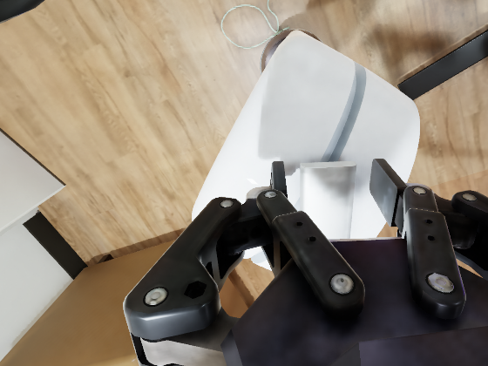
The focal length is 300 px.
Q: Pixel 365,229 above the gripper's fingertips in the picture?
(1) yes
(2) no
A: 2
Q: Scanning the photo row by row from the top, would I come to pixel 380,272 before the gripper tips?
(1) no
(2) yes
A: 1
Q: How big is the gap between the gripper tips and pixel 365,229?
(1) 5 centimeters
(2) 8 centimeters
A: 1
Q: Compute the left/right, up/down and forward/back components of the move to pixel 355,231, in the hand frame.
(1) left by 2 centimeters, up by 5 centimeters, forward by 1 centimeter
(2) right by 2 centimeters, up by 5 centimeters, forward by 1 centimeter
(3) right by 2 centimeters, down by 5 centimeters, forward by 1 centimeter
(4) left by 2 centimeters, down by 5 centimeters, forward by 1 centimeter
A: 3
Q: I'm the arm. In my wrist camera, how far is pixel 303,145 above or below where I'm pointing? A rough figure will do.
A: Up by 1 centimeter.
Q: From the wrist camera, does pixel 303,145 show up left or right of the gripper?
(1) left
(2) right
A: 1
